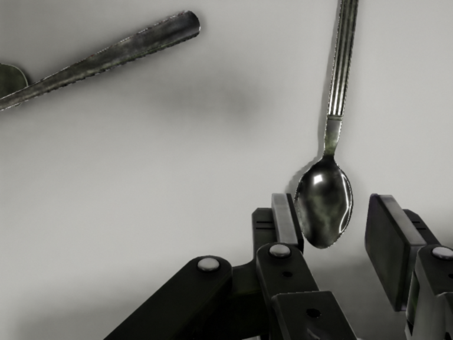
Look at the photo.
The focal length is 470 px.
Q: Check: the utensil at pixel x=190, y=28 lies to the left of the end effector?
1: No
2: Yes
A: 2
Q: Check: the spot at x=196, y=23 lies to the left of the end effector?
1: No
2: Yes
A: 2
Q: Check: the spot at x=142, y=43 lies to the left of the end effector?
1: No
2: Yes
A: 2
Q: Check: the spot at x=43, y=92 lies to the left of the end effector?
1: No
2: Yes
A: 2
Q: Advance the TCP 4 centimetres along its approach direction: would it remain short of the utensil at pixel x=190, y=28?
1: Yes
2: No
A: 1
